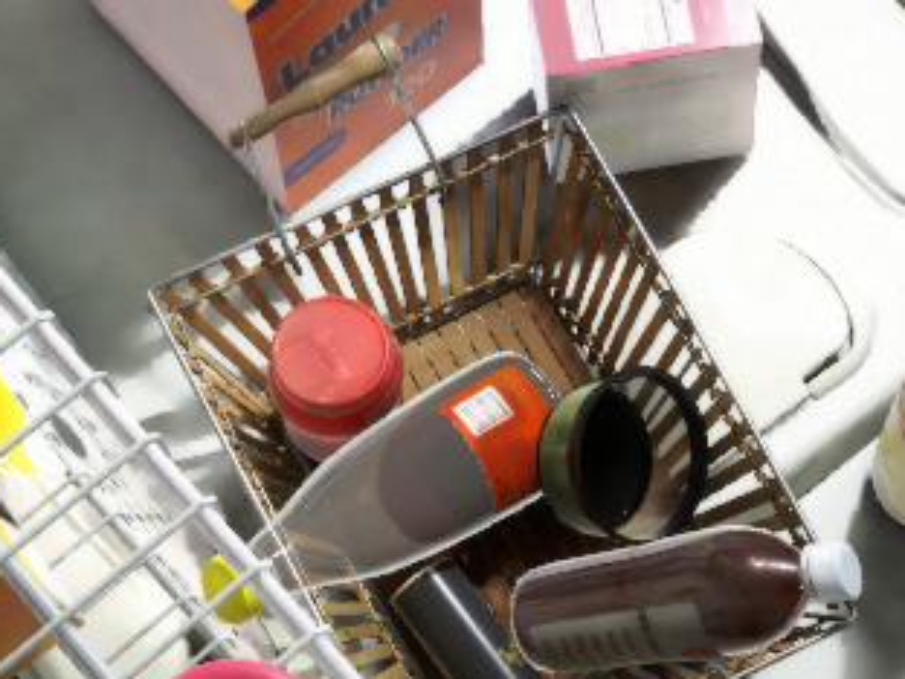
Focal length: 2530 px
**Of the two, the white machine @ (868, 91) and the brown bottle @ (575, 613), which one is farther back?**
the white machine

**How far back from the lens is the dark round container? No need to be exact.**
about 4 feet

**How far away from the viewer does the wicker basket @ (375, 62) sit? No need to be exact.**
about 4 feet

